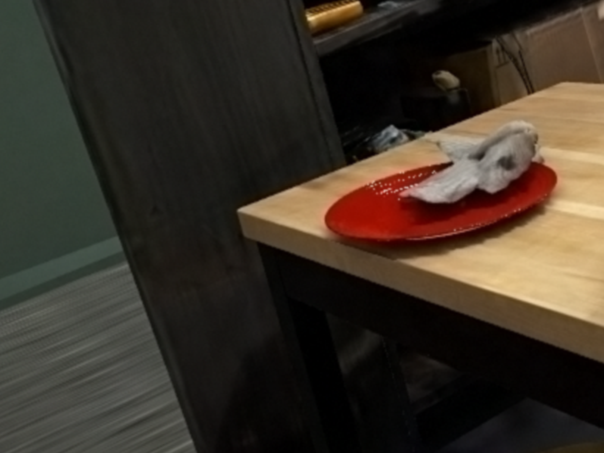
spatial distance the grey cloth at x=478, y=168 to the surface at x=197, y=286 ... 61 centimeters
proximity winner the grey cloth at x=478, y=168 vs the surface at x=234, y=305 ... the grey cloth at x=478, y=168
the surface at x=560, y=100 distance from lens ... 153 centimeters
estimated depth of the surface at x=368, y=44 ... 227 centimeters
